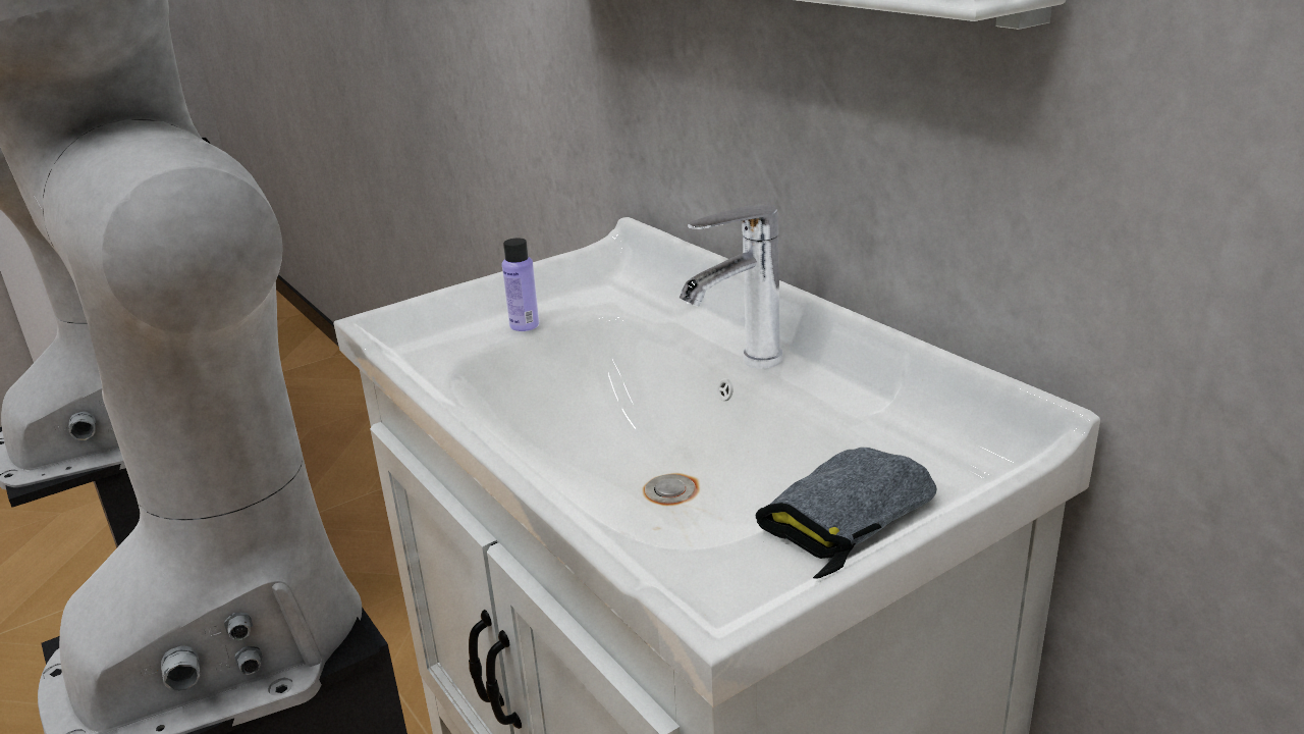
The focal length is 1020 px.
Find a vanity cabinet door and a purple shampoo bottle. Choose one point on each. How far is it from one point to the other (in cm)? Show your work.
Vanity cabinet door: at (567, 668), depth: about 102.3 cm
Purple shampoo bottle: at (524, 271), depth: about 132.0 cm
Offset across the image: about 43.3 cm
Depth offset = 132.0 - 102.3 = 29.7 cm
Distance = sqrt(offset across the image^2 + depth offset^2) = sqrt(43.3^2 + 29.7^2) = 52.5 cm
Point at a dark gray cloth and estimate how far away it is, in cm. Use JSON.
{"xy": [851, 478], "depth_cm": 93.4}
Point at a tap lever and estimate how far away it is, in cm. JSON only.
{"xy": [756, 221], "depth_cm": 115.2}
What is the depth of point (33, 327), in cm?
236.5
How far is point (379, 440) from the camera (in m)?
1.319
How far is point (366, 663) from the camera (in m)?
0.738
